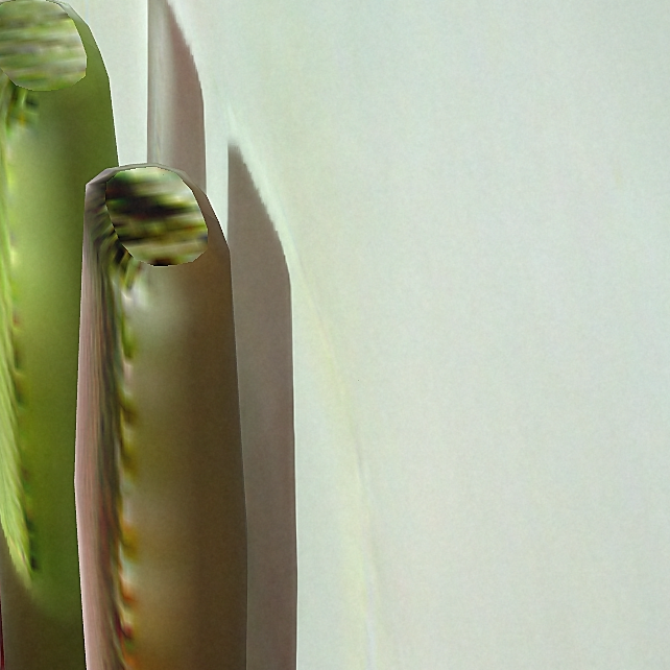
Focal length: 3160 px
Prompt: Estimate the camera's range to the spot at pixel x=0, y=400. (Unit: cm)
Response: 42.0 cm

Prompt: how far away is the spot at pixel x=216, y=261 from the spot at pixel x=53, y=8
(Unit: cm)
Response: 6.2 cm

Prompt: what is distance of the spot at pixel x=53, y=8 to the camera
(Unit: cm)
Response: 40.6 cm

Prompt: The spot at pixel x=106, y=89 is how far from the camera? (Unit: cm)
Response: 39.5 cm

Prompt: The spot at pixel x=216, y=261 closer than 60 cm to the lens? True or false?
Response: true

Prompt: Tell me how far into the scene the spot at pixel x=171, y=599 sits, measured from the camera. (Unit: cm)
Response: 37.5 cm

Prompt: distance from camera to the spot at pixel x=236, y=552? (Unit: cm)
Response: 37.7 cm

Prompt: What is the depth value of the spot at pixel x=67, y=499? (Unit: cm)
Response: 42.1 cm

